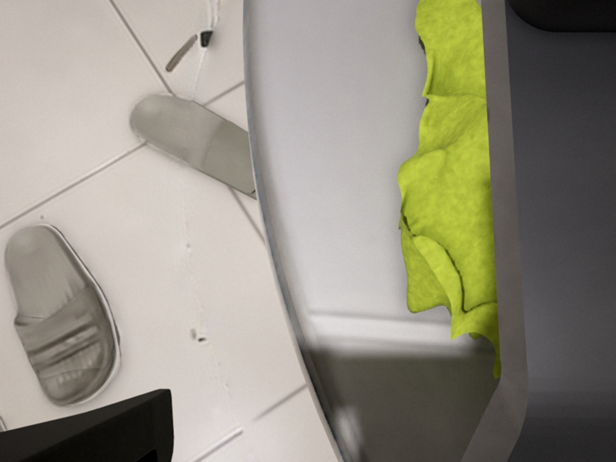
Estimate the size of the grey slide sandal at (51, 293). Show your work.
True span ≈ 27.9 cm
Endpoints: (24, 228), (95, 397)
Span in pixels = sqrt((95 - 24)^2 + (397 - 228)^2) = 183 px
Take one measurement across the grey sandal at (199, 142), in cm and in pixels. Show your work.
True span ≈ 9.6 cm
Endpoints: (188, 166), (215, 113)
Span in pixels = sqrt((215 - 188)^2 + (166 - 113)^2) = 59 px
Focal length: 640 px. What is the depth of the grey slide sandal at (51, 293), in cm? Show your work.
Distance = focal length * true span / span in pixels = 640 * 27.9 / 183 = 97.6 cm
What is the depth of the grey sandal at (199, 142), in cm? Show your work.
Distance = focal length * true span / span in pixels = 640 * 9.6 / 59 = 104.1 cm
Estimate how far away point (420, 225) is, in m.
0.227
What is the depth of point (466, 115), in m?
0.227
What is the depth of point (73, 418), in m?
0.100
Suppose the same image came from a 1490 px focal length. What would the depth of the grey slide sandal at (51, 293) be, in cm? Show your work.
Distance = focal length * true span / span in pixels = 1490 * 27.9 / 183 = 227.2 cm
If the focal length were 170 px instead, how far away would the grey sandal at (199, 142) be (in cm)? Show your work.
Distance = focal length * true span / span in pixels = 170 * 9.6 / 59 = 27.7 cm
